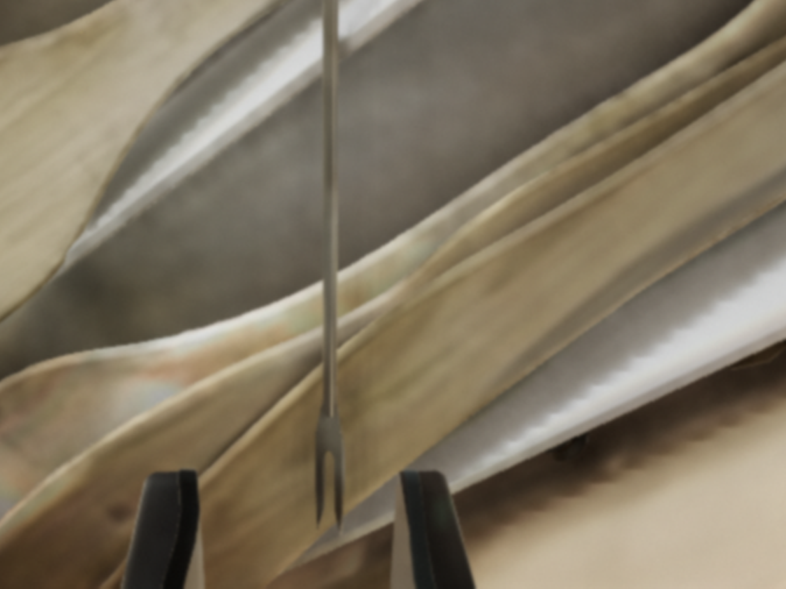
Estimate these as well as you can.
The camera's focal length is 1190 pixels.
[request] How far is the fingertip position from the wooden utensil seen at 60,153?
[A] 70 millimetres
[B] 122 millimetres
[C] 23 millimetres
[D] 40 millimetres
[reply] B
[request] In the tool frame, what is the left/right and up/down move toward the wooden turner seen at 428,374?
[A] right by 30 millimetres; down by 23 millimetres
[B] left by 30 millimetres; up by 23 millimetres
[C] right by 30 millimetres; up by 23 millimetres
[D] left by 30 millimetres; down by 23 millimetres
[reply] A
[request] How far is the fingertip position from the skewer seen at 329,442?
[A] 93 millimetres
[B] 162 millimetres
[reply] A
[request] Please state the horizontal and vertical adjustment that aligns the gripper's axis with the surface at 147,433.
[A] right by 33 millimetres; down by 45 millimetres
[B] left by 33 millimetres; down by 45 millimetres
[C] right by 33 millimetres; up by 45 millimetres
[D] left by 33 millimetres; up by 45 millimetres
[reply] B
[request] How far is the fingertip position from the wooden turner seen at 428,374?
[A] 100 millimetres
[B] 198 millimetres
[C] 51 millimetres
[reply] A
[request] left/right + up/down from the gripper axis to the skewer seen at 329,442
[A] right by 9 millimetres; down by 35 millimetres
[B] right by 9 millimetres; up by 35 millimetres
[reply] A
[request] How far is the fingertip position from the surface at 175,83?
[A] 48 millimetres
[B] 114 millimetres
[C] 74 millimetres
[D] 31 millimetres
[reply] B
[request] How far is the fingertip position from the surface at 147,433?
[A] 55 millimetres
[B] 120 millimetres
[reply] B
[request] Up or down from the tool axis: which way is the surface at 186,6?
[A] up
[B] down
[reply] A
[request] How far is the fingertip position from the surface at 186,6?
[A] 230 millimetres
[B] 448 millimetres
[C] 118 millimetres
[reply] C
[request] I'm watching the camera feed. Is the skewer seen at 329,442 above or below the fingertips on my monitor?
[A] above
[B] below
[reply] A
